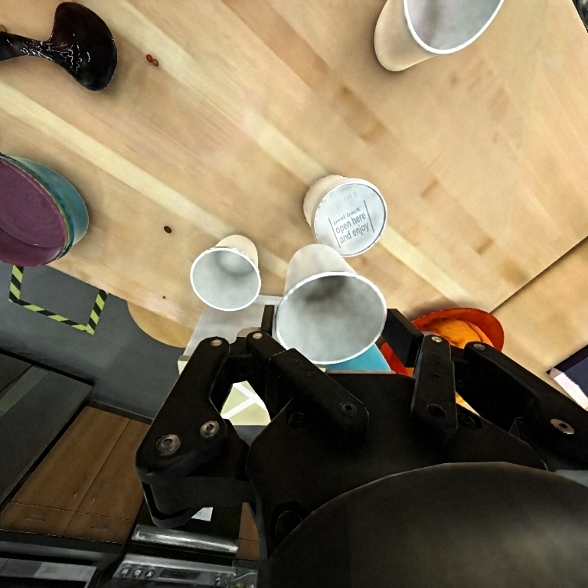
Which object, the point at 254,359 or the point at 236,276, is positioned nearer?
the point at 254,359

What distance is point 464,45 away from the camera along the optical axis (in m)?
0.177

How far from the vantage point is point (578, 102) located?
27.2 centimetres

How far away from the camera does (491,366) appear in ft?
0.325

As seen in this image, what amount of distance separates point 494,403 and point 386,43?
0.305 m

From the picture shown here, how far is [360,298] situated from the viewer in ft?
0.621

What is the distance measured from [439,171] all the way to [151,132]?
35.8cm

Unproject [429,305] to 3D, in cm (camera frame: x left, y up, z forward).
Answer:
(-24.3, -2.1, 41.2)

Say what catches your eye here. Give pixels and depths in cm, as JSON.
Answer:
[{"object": "white cup", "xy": [316, 301], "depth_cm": 23.5}, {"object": "black spoon", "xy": [74, 26], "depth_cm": 21.4}]

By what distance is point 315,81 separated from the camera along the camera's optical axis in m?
0.249

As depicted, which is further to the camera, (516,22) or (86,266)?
(86,266)

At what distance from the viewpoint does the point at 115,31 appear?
0.731ft

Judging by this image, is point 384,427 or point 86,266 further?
point 86,266

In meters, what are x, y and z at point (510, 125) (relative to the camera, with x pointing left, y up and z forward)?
(-0.265, 0.207, 0.280)

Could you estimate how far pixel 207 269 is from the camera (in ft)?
0.969

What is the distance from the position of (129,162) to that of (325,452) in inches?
14.23

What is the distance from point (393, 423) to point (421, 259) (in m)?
0.353

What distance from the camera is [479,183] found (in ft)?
1.022
